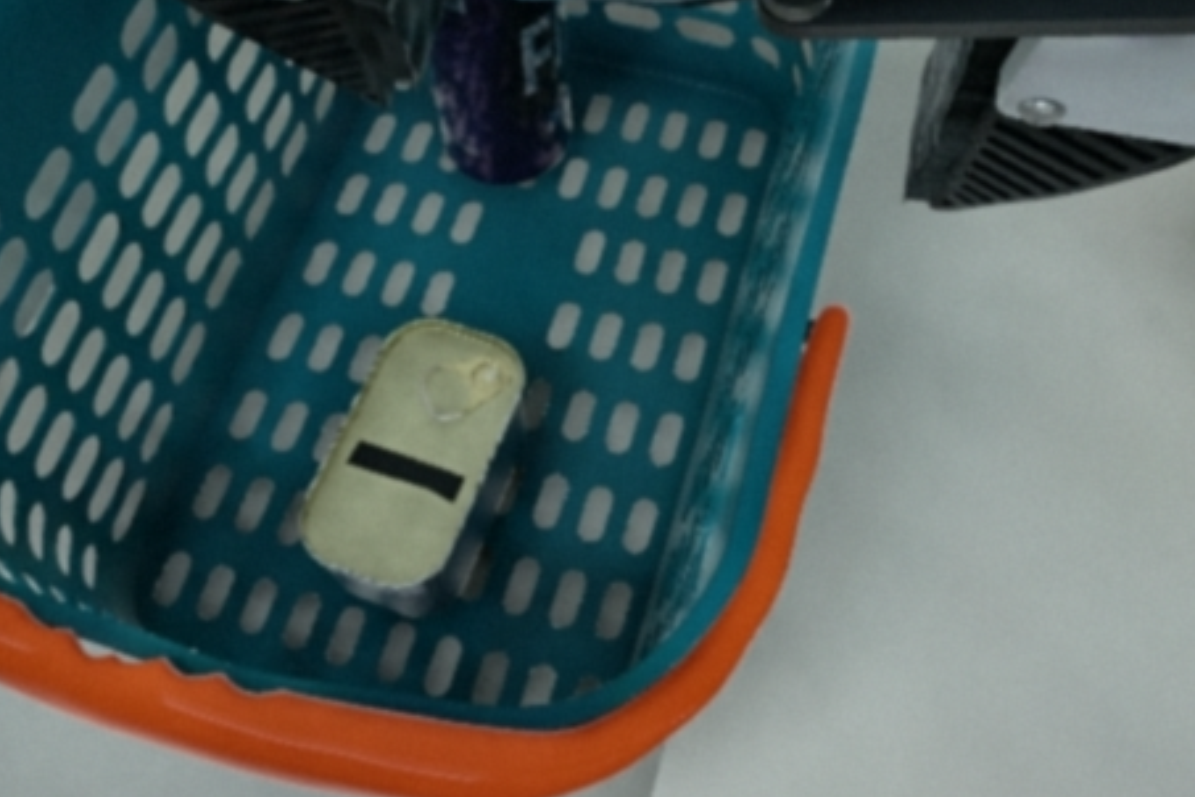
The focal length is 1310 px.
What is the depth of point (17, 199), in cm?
40.3
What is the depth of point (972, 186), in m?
0.215
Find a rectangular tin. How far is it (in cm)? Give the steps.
Position in the image: (449, 383)
Edges: (359, 599), (477, 330)
Size in the image = sqrt((477 - 359)^2 + (599 - 330)^2) = 294 px
True size ≈ 10.6 cm
Distance = focal length * true size / size in the image = 1310 * 10.6 / 294 = 47.2 cm
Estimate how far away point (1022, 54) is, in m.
0.160
